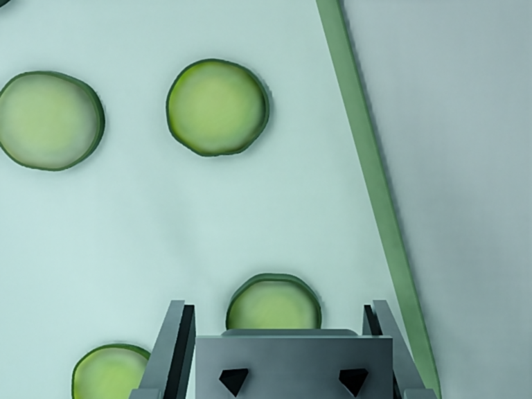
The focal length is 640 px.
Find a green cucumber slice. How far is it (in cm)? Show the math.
Position in the image: (211, 118)
Endpoints: (174, 79), (259, 135)
Span in pixels = √((259 − 174)² + (135 − 79)²) = 102 px
Real span ≈ 3.1 cm
Depth = focal length × real span / span in pixels = 640 × 3.1 / 102 = 19.5 cm
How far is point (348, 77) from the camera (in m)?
0.200
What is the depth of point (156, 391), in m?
0.146
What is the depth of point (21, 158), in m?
0.200
